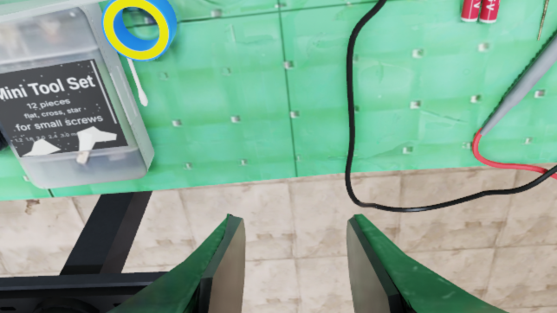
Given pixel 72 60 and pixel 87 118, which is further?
pixel 87 118

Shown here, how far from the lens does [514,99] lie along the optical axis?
0.310 meters

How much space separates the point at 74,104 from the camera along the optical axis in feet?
0.991

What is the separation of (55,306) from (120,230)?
0.119 metres

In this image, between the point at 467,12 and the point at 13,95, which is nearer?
the point at 467,12

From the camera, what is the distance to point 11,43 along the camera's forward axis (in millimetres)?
280

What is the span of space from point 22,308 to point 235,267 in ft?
1.364

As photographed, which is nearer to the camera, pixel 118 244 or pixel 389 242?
pixel 389 242

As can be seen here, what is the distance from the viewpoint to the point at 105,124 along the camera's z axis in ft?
1.019

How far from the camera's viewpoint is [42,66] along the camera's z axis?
0.944ft

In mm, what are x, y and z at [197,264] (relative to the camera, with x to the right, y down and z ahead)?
(-18, 24, 103)

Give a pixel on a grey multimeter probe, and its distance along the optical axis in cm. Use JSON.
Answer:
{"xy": [543, 60], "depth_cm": 29.3}

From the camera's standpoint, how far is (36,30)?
0.275 meters

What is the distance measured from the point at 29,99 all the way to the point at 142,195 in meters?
0.321

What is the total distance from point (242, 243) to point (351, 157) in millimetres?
218

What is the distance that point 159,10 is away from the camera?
0.899 ft

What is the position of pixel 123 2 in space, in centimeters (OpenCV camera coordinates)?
(-8.9, -8.9, 27.1)

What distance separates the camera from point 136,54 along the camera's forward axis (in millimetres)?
289
